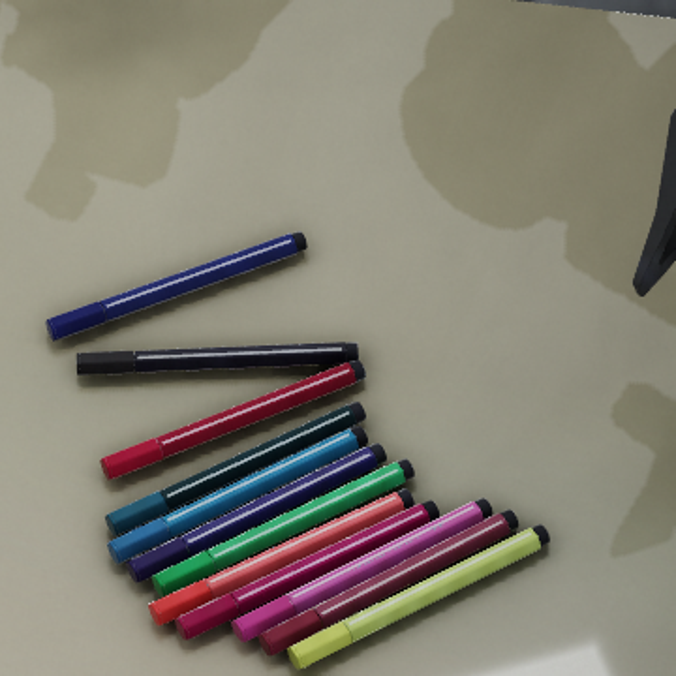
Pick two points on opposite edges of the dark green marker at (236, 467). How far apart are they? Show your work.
Physical size: about 10.2 cm
Edges: (165, 500), (364, 409)
Size in the image = sqrt((364 - 165)^2 + (500 - 409)^2) = 219 px
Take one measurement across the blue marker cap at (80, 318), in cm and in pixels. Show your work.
Physical size: about 2.7 cm
Edges: (46, 331), (103, 311)
Size in the image = sqrt((103 - 46)^2 + (331 - 311)^2) = 60 px
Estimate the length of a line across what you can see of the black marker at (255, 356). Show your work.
Physical size: about 10.3 cm
Edges: (133, 361), (358, 352)
Size in the image = sqrt((358 - 133)^2 + (361 - 352)^2) = 225 px
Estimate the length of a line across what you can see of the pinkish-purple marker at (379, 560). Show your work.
Physical size: about 10.2 cm
Edges: (293, 604), (491, 505)
Size in the image = sqrt((491 - 293)^2 + (604 - 505)^2) = 221 px
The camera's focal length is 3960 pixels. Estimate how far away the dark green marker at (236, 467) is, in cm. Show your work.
Distance from the camera = focal length * physical size / size in the image = 3960 * 10.2 / 219 = 184.4 cm
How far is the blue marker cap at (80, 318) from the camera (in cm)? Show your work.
Distance from the camera = focal length * physical size / size in the image = 3960 * 2.7 / 60 = 178.2 cm
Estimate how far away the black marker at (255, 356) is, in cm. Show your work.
Distance from the camera = focal length * physical size / size in the image = 3960 * 10.3 / 225 = 181.3 cm
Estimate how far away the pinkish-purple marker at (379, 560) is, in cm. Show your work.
Distance from the camera = focal length * physical size / size in the image = 3960 * 10.2 / 221 = 182.8 cm
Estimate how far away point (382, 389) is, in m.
1.80
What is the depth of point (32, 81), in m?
1.93
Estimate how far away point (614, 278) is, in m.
1.83
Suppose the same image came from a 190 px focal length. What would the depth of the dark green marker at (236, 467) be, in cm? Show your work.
Distance from the camera = focal length * physical size / size in the image = 190 * 10.2 / 219 = 8.8 cm
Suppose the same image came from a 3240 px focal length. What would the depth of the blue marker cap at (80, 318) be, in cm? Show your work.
Distance from the camera = focal length * physical size / size in the image = 3240 * 2.7 / 60 = 145.8 cm
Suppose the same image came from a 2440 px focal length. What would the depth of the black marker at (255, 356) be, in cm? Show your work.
Distance from the camera = focal length * physical size / size in the image = 2440 * 10.3 / 225 = 111.7 cm
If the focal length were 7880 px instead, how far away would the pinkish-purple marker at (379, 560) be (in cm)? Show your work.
Distance from the camera = focal length * physical size / size in the image = 7880 * 10.2 / 221 = 363.7 cm
